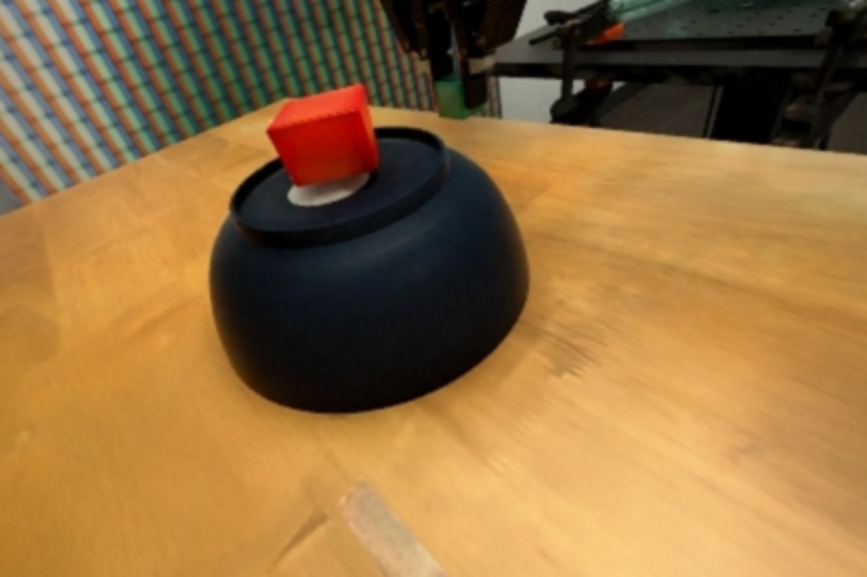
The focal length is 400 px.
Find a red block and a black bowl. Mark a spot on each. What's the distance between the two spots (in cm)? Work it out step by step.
Red block: pixel (301, 141), depth ≈ 15.9 cm
Black bowl: pixel (288, 303), depth ≈ 14.6 cm
Gap in the image plane ≈ 6.3 cm
Depth gap = 15.9 − 14.6 = 1.3 cm
Distance = √(gap in the image plane² + depth gap²) = √(6.3² + 1.3²) = 6.4 cm
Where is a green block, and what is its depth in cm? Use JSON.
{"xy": [456, 108], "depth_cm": 31.4}
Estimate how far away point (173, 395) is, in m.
0.19
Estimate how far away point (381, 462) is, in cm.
13.9
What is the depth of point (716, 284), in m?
0.17
